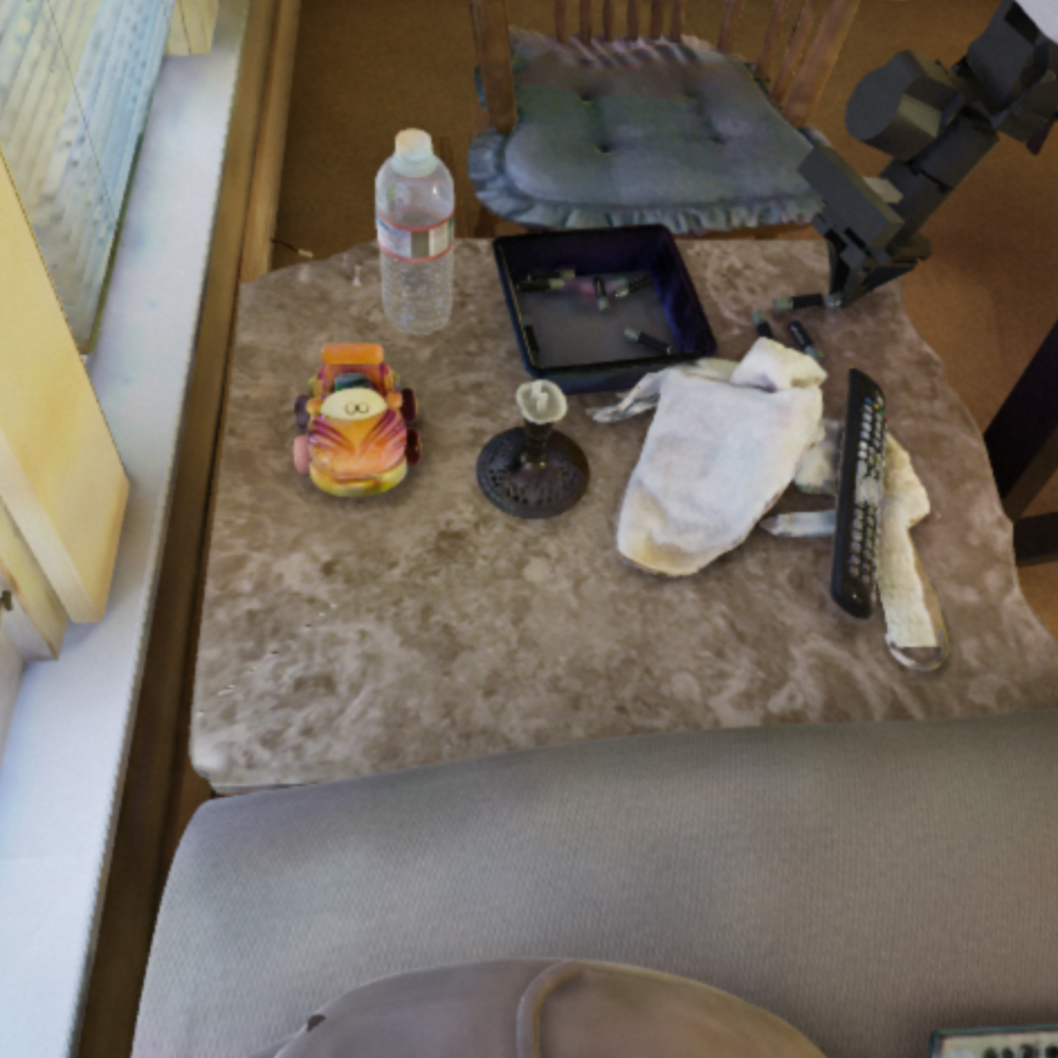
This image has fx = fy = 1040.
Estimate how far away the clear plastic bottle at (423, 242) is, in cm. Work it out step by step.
Actual size ~ 6.1 cm
Endpoints: (379, 242), (453, 242)
Size in pixels = 453 - 379 = 74 px
Distance = focal length * actual size / size in pixels = 1040 * 6.1 / 74 = 85.7 cm
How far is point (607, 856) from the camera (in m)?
0.529
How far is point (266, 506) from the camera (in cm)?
81.3
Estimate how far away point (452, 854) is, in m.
0.532
